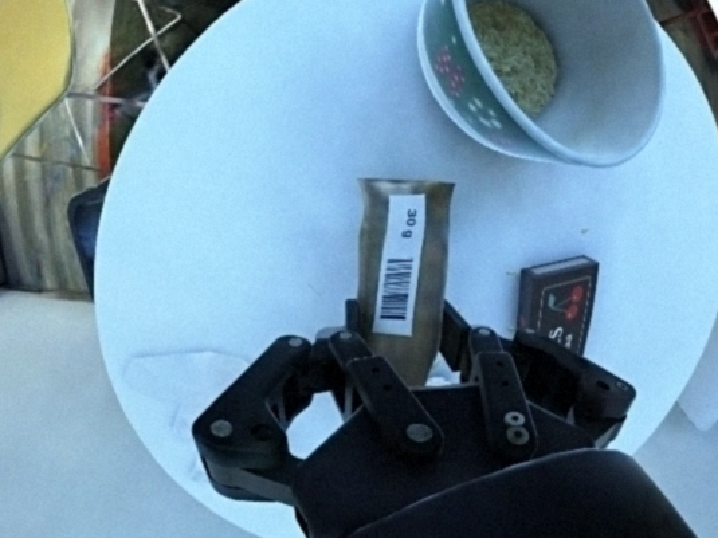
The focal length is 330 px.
Depth to the seat at pixel (x=27, y=59), please. Round it. Say it as you would aloud.
=> Twelve inches.
Depth to the surface at (x=646, y=125), please. Round it. Say it as you would aloud.
=> Four inches.
Depth to the surface at (x=345, y=108), please. Round it. Say it as you would aloud.
=> Seven inches.
